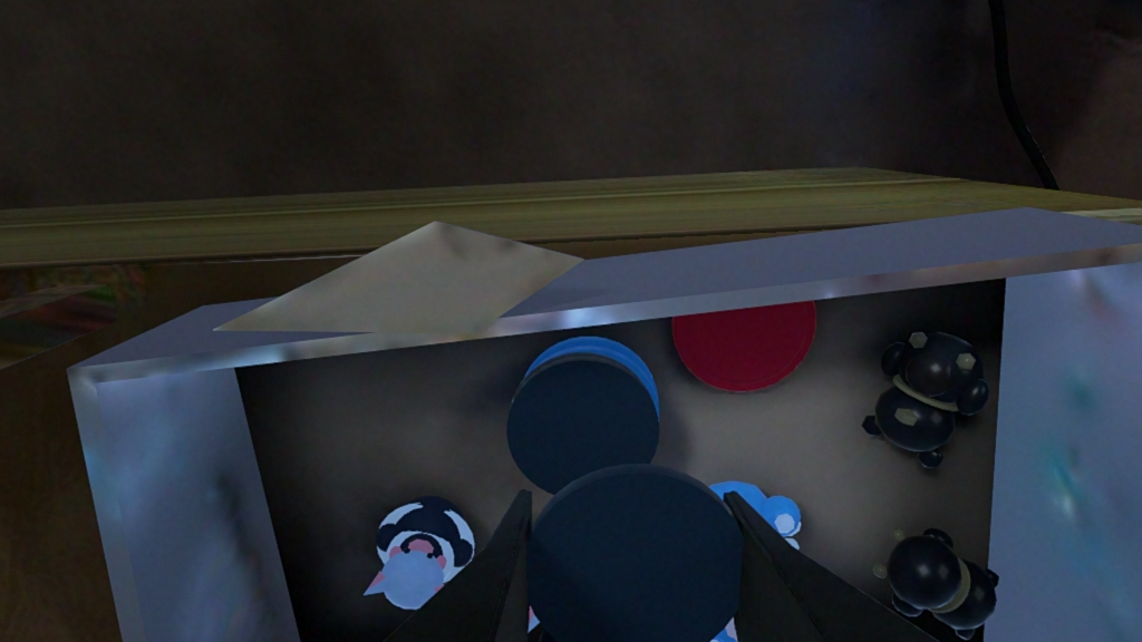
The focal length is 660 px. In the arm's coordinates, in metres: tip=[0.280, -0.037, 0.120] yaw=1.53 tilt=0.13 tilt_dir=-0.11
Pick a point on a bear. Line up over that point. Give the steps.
Bear: at (928, 416)
Where the gripper would land: (616, 448)
Error right in the image ≈ 0.096 m
Error up in the image ≈ 0.008 m
Image right, in the arm's axes = (cos(yaw), sin(yaw)) = (cos(1.53), sin(1.53)) = (0.041, 0.999)
Image up, in the arm's axes = (-sin(yaw), cos(yaw)) = (-0.999, 0.041)
Move = error right × image right + error up × image up = 0.096 × (0.041, 0.999) + 0.008 × (-0.999, 0.041) = (-0.004, 0.096) m
Goal = tip + move = (0.280, -0.037) + (-0.004, 0.096) = (0.276, 0.059) m
Length of the move = √((-0.004)² + 0.096²) = 0.096 m
Lined up before moving (within 0.02 m)? 0.096 ≥ 0.02, so no
